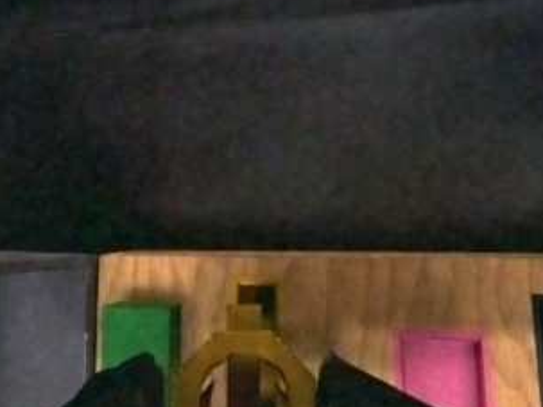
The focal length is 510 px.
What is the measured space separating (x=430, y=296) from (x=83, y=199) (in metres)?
0.109

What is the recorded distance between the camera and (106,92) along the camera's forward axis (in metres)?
0.164

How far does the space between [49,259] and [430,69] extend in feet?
0.379

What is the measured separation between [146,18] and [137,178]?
0.054 meters

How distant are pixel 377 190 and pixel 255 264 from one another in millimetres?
43

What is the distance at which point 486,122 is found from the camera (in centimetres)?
14.3

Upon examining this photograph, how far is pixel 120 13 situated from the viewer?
0.165 meters

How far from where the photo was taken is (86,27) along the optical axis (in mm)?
168

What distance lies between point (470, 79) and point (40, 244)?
0.143m

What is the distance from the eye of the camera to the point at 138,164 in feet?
0.530

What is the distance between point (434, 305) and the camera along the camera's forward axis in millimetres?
123

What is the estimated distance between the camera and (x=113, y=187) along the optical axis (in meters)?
0.163

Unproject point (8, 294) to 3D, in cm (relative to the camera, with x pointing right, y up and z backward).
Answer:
(-8.0, -2.7, -15.3)

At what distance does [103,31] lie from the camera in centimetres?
16.6

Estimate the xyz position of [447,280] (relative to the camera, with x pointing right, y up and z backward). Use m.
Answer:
(0.040, -0.017, -0.123)

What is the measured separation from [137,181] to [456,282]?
0.097m

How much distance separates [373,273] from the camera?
0.412 ft

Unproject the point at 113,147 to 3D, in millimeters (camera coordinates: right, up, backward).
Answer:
(-52, 19, -163)
